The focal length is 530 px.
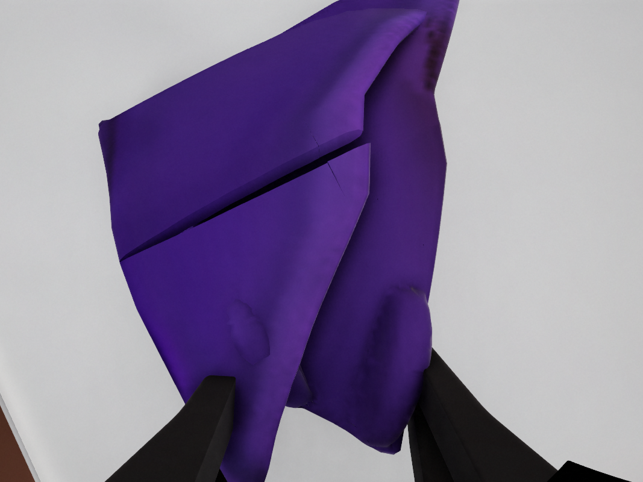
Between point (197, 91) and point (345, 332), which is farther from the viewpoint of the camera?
point (197, 91)

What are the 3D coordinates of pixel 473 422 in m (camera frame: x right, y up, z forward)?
(0.025, -0.030, 0.090)

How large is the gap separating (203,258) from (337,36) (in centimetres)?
7.3

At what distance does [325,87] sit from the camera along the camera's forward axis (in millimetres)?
124

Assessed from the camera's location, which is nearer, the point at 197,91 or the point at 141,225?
the point at 141,225

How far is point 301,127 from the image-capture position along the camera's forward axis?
11.6 cm

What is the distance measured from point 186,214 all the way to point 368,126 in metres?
0.047

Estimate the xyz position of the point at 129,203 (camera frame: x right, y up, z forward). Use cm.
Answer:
(-4.3, 0.8, 11.9)

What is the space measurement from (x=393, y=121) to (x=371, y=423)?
0.067 m

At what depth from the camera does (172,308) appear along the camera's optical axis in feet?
0.351

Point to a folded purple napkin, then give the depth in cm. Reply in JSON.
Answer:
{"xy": [270, 148], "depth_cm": 11.5}

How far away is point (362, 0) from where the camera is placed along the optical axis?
0.155 m

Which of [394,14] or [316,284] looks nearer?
[316,284]

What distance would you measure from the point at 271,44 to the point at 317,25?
0.014 meters

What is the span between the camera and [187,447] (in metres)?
0.083

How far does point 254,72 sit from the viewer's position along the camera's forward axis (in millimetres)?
142

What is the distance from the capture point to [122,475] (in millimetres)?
76

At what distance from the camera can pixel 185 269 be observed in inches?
4.26
